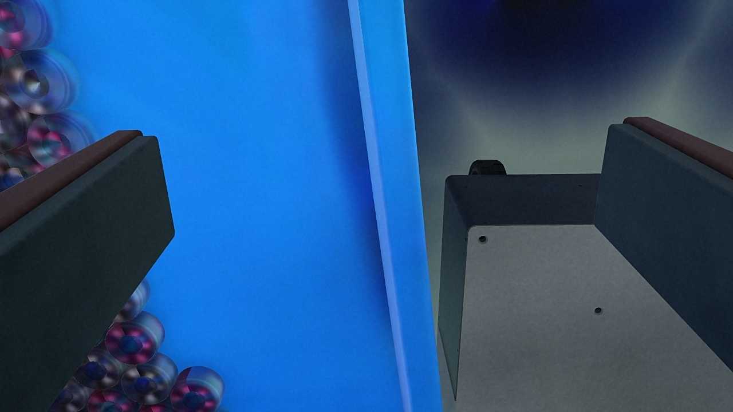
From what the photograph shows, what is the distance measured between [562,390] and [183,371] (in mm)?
585

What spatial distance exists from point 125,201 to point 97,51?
26.0 centimetres

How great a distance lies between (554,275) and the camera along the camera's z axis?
69.1 cm

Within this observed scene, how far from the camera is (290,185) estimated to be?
326mm

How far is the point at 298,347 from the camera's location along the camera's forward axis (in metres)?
0.37

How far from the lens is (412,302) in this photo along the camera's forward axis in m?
0.27

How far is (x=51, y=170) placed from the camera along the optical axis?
0.236 feet

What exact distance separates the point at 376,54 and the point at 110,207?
0.536 ft

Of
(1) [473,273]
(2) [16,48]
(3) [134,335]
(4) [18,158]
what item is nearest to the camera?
(2) [16,48]

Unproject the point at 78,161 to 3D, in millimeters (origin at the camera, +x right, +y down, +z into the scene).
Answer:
(-41, -6, 76)

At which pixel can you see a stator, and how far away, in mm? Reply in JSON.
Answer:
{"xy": [147, 331], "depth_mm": 348}

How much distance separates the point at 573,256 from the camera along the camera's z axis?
681 millimetres

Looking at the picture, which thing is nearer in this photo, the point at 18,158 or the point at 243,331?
the point at 18,158

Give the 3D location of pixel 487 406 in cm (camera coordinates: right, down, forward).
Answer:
(17.6, 29.4, 77.4)

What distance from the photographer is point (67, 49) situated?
0.29 meters

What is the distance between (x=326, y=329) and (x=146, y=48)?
210 mm

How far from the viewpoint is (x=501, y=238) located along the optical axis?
26.38 inches

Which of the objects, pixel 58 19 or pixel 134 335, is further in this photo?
pixel 134 335
